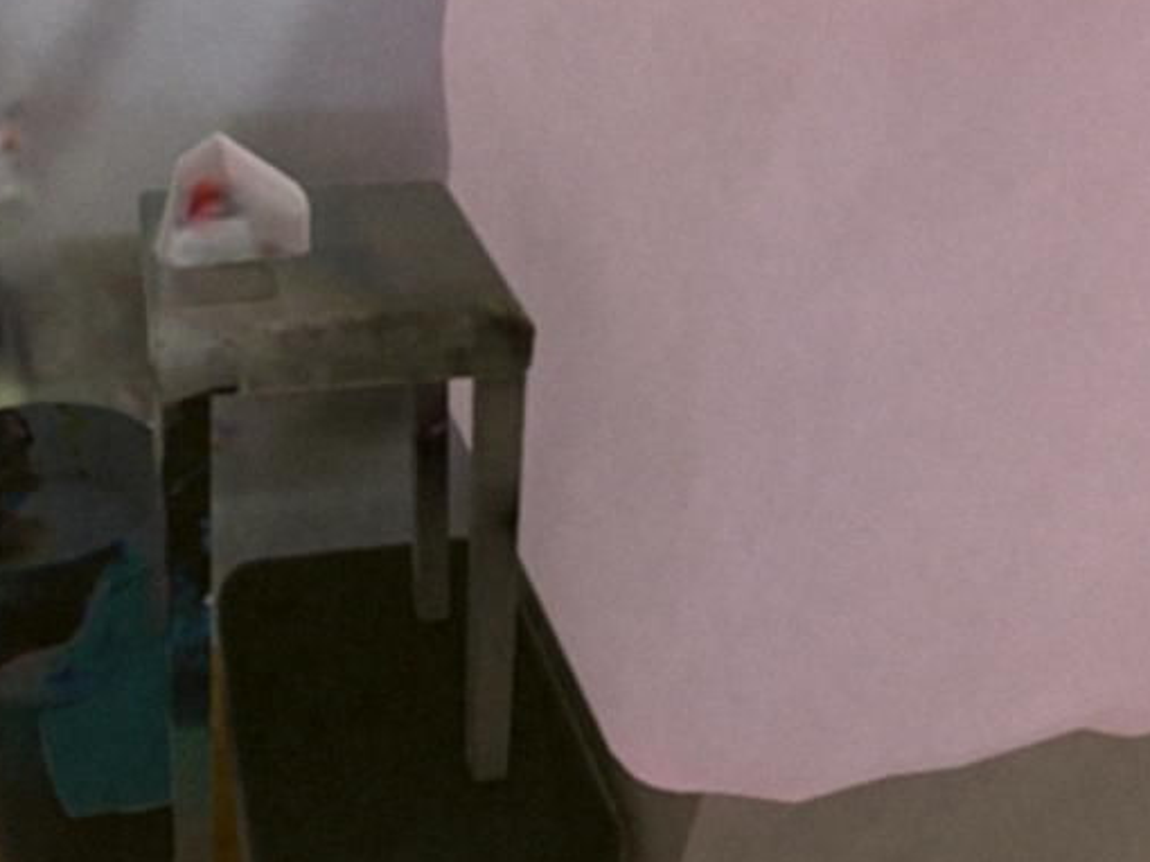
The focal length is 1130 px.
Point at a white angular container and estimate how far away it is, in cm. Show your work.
Location: (219, 206)
Endpoints: (169, 199), (306, 199)
Apparent size = 306 - 169 = 137 px
True size ≈ 8.2 cm
Depth = focal length * true size / apparent size = 1130 * 8.2 / 137 = 67.6 cm
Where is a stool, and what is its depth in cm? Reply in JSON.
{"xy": [285, 317], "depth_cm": 69.8}
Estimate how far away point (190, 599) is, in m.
0.78
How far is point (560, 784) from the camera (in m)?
0.97
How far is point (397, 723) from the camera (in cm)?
101.6
